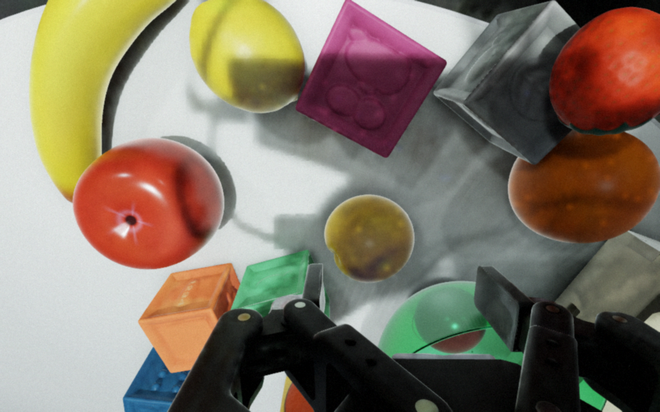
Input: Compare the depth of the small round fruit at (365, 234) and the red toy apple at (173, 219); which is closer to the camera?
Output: the red toy apple
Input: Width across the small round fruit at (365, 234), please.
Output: approx. 2.2in
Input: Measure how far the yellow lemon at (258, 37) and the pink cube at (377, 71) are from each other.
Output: approx. 2.2in
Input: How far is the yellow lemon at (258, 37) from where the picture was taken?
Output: approx. 5.9in
